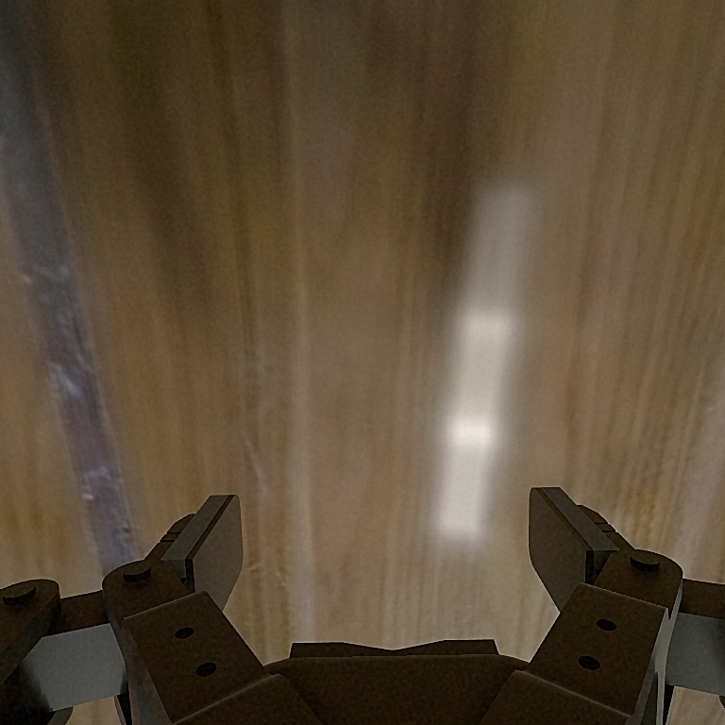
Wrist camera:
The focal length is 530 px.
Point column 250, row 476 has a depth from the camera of twenty-three centimetres.
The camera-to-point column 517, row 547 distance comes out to twenty-four centimetres.
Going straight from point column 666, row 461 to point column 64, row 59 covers twenty-seven centimetres.
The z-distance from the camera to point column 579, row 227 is nineteen centimetres.
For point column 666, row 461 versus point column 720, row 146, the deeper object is point column 666, row 461.
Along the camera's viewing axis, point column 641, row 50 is seventeen centimetres out.
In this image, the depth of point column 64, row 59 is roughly seventeen centimetres.
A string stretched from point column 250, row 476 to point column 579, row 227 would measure sixteen centimetres.
